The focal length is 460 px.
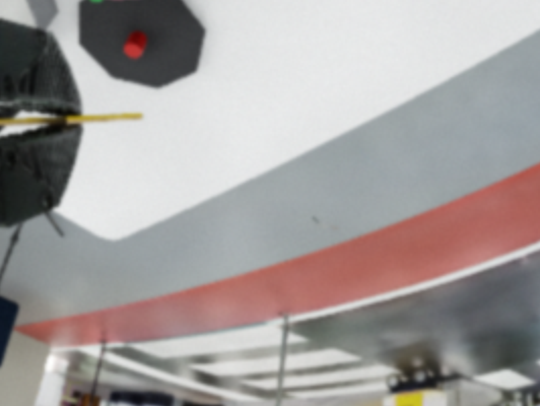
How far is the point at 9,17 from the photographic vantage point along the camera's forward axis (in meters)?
0.472

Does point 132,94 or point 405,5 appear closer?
point 405,5

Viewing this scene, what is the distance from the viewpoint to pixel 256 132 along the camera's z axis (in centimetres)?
62.6

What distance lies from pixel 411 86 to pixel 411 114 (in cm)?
121.0

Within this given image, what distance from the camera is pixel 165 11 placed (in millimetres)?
455

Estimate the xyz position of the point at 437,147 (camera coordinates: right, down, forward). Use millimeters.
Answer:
(694, -211, 1822)

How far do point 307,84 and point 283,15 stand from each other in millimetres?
103

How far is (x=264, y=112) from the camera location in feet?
1.940

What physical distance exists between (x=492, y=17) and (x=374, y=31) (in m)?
0.136

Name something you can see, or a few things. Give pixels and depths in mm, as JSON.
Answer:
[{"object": "lid", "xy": [161, 45], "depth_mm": 496}]

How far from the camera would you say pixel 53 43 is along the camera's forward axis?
14.8 cm

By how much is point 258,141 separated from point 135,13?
0.254 metres

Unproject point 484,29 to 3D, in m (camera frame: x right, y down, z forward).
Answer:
(0.244, -0.183, 0.453)

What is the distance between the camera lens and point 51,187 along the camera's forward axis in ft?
0.491

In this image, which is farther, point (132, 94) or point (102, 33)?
point (132, 94)

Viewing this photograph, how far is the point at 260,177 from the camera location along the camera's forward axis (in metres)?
2.068

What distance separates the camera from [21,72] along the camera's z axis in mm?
125
